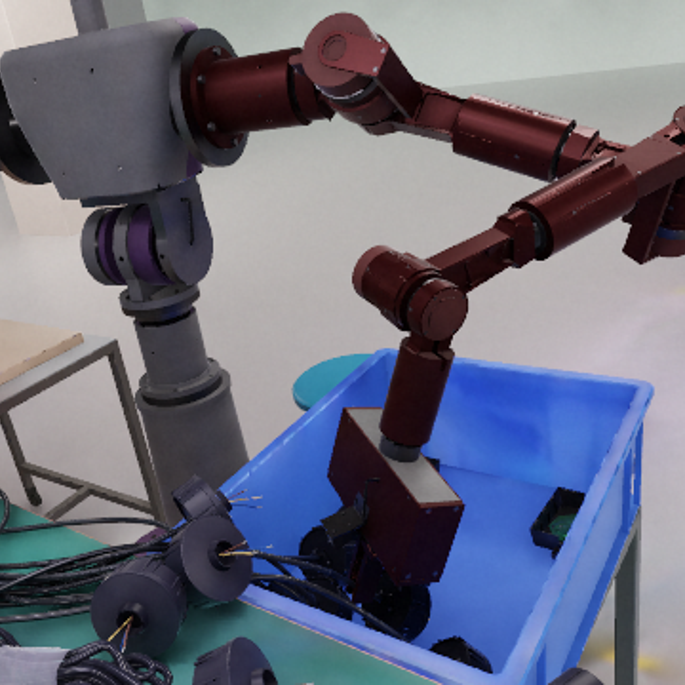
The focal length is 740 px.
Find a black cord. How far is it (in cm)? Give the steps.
Pixel: (195, 547)
Opposite edges: (171, 540), (247, 586)
Size in the image = √((247 − 171)² + (586 − 540)²) = 89 px
True size ≈ 7.3 cm
Depth = focal length × true size ÷ size in the image = 740 × 7.3 ÷ 89 = 60.7 cm
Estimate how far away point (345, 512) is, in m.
0.692
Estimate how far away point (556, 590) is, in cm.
57.7
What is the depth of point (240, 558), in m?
0.614
